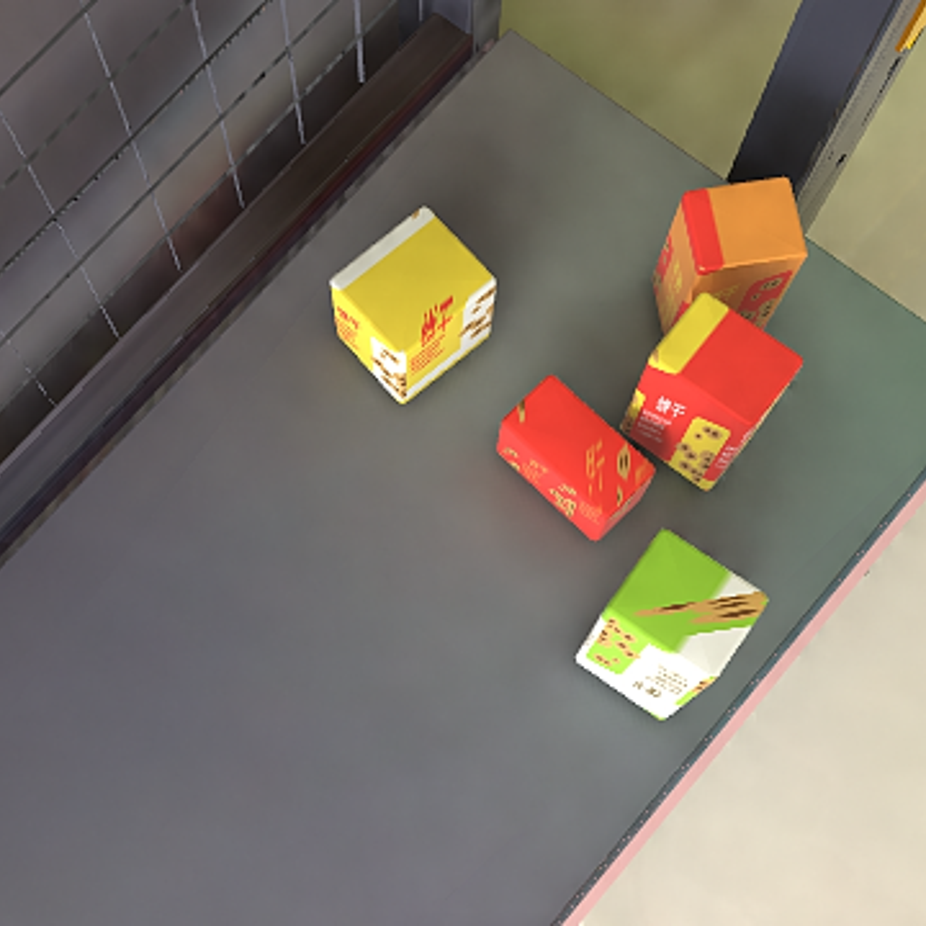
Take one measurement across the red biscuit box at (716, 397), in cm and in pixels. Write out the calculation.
Real span ≈ 5.7 cm
Endpoints: (652, 352), (758, 427)
Span in pixels = √((758 - 652)² + (427 - 352)²) = 130 px
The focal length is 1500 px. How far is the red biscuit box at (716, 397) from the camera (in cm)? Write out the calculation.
Depth = focal length × real span / span in pixels = 1500 × 5.7 / 130 = 65.8 cm
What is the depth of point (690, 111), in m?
1.008
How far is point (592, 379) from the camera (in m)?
0.777
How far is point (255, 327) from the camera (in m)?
0.801
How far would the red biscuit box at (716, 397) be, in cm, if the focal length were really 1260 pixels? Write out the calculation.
Depth = focal length × real span / span in pixels = 1260 × 5.7 / 130 = 55.2 cm
